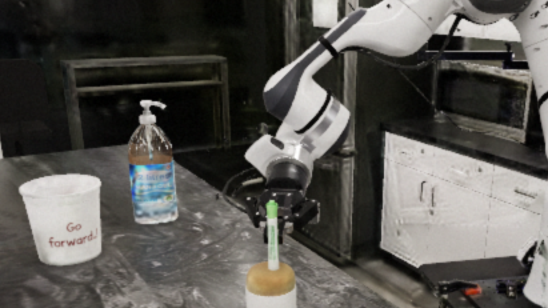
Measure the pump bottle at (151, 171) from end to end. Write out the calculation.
Real size: about 24.6 cm
Edges: (146, 124), (157, 222)
Size in pixels = sqrt((157 - 146)^2 + (222 - 124)^2) = 99 px
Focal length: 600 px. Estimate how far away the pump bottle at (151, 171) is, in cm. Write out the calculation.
Distance = focal length * real size / size in pixels = 600 * 24.6 / 99 = 149.1 cm
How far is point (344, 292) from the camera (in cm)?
120.0
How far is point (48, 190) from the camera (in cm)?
134.4
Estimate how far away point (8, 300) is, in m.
1.14
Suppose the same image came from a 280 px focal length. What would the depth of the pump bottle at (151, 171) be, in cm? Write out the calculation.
Distance = focal length * real size / size in pixels = 280 * 24.6 / 99 = 69.6 cm
